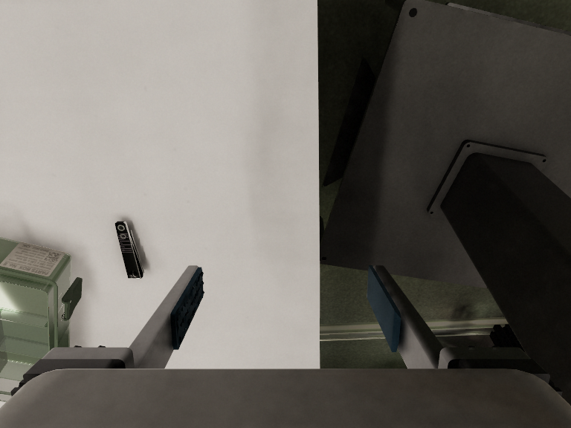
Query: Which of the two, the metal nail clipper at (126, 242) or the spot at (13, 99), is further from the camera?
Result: the metal nail clipper at (126, 242)
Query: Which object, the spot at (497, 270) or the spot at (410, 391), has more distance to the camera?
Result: the spot at (497, 270)
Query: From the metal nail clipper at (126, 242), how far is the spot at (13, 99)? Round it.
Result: about 12 centimetres
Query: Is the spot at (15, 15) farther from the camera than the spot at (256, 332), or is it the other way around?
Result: the spot at (256, 332)
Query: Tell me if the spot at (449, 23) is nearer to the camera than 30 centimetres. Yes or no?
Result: no
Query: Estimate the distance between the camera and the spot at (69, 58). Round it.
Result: about 21 centimetres
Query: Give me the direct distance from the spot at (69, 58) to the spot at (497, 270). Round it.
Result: about 61 centimetres
